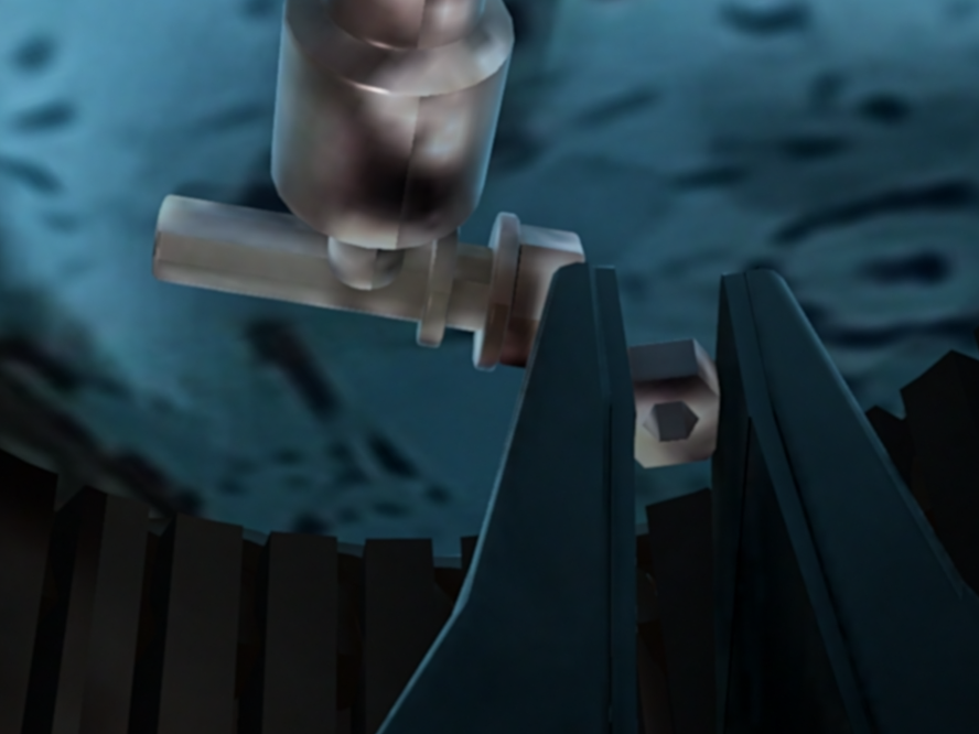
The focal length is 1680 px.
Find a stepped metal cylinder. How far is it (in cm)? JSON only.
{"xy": [430, 30], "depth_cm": 8.0}
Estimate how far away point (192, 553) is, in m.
0.12
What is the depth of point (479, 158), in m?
0.09
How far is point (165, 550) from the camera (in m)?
0.12
